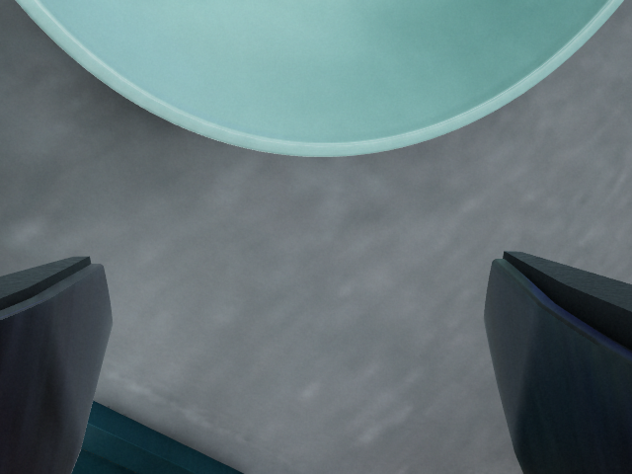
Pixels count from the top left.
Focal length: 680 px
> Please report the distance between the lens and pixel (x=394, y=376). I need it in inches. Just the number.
9.1
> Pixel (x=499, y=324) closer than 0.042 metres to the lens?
No
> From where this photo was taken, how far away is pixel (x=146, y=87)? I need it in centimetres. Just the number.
11.1
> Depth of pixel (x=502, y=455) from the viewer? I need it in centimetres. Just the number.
26.3
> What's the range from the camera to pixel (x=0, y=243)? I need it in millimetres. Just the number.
179
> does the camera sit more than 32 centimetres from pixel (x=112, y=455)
No
